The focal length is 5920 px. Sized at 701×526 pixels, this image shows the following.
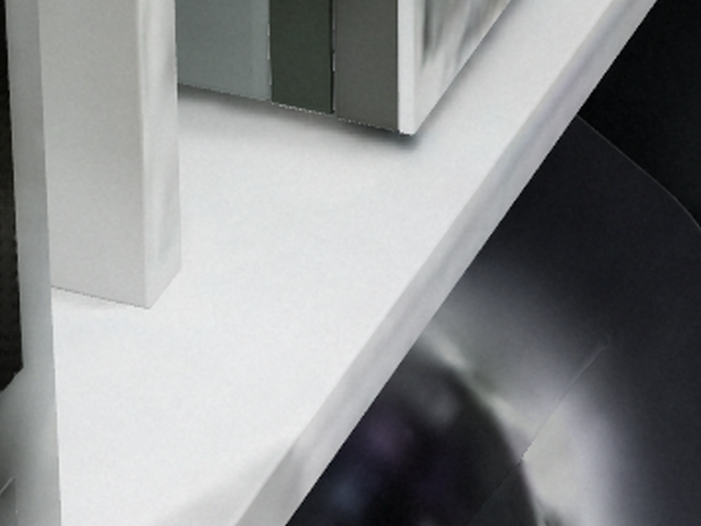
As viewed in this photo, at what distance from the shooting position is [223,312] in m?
1.27

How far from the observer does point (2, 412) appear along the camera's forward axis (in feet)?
3.69

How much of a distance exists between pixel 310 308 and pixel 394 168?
58 mm

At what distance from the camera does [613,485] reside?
172.3 centimetres

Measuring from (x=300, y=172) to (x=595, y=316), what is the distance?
431mm

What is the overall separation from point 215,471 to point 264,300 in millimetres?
64

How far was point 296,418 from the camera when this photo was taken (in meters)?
1.24

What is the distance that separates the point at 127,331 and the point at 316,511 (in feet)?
1.21

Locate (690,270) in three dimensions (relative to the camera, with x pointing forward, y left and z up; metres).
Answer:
(1.782, -0.102, -0.002)

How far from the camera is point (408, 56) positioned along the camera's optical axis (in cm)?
130.8

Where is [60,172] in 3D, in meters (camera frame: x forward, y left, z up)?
(1.264, 0.062, 0.019)

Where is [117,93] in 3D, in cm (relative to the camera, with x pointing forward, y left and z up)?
(124.6, 4.9, 3.6)

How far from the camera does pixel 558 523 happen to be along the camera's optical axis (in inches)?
66.77

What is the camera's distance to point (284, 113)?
134.0cm

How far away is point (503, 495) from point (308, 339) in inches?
16.53

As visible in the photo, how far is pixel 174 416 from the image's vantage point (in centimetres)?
124.2

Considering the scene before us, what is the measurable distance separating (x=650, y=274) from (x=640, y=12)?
36.8 cm

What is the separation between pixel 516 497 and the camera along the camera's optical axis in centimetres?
168.3
